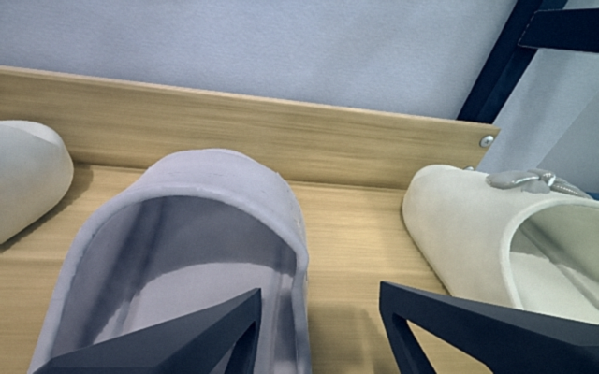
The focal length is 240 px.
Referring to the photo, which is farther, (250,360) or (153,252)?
(153,252)

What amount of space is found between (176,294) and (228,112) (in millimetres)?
150

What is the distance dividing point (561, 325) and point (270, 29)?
0.244 meters

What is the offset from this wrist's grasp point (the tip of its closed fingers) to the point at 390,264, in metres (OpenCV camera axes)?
(0.059, 0.008, 0.070)

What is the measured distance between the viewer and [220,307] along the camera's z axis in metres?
0.068

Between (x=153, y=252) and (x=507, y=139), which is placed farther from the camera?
(x=507, y=139)

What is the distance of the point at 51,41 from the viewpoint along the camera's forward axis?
20.3 centimetres

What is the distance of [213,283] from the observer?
4.77 inches

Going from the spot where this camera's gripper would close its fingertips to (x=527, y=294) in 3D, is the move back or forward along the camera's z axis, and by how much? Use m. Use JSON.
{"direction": "forward", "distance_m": 0.034}

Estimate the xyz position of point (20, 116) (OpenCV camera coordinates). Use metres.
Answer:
(-0.236, -0.060, 0.198)

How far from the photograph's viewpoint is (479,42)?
0.732 ft

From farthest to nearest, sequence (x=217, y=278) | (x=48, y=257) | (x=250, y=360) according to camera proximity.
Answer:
(x=48, y=257), (x=217, y=278), (x=250, y=360)

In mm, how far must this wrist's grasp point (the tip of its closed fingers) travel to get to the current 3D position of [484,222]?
109

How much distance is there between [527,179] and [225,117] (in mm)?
223

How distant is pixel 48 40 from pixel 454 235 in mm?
359

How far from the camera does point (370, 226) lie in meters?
0.208

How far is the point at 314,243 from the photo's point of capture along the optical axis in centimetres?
18.3

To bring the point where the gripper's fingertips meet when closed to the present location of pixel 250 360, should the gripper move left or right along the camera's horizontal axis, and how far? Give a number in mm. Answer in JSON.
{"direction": "left", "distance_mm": 27}

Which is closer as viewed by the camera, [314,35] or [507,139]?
[314,35]

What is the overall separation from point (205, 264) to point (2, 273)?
0.382 feet

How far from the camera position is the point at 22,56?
0.682 feet

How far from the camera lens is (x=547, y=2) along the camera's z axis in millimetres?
185

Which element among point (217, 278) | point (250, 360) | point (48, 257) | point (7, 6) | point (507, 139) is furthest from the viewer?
point (507, 139)

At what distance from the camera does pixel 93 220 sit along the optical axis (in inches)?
3.15

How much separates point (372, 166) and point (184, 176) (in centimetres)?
19.7

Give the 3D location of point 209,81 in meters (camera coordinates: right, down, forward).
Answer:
(-0.088, -0.102, 0.228)

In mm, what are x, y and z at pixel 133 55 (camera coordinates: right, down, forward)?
(-150, -119, 212)
